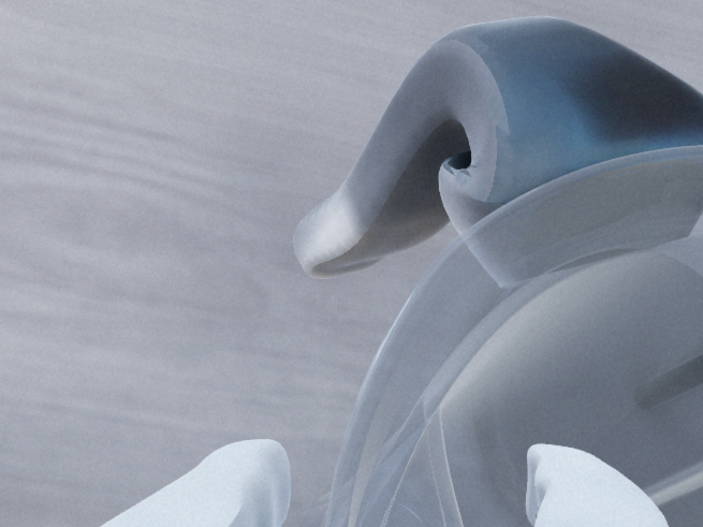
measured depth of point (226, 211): 39.9cm
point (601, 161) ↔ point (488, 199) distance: 2.2cm
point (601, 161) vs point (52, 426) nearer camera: point (601, 161)
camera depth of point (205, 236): 39.3cm
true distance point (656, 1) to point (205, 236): 23.3cm
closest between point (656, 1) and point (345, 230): point (345, 230)
